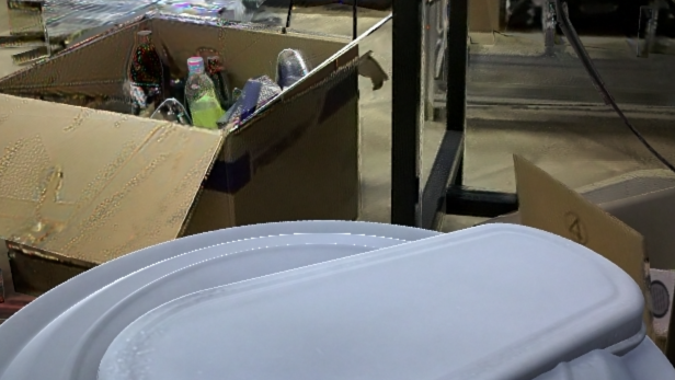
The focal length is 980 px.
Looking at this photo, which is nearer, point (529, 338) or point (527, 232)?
point (529, 338)

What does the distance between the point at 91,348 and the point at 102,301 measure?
0.037 feet

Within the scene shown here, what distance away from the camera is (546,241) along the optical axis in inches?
5.46

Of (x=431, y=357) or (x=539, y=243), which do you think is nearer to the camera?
(x=431, y=357)

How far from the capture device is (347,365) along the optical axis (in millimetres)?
109

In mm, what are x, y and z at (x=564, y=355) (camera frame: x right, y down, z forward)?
(26, 19, 114)

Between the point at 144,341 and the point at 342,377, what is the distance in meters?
0.02

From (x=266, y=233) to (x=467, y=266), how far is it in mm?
34

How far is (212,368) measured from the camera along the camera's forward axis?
107 mm

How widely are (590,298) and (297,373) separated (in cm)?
4.1

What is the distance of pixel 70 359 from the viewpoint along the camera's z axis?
0.11m

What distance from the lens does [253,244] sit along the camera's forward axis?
0.460 ft

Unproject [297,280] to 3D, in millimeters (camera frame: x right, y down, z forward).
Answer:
(-5, 12, 126)

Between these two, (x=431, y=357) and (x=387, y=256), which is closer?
(x=431, y=357)

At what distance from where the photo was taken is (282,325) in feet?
0.38

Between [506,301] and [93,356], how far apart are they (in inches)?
1.97

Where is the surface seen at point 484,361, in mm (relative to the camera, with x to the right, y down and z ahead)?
(16, 19, 110)

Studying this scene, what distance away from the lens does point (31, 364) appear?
0.12 m

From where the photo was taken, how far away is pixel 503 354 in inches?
4.41

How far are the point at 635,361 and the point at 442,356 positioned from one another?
1.03 inches

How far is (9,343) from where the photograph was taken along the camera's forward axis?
0.12m
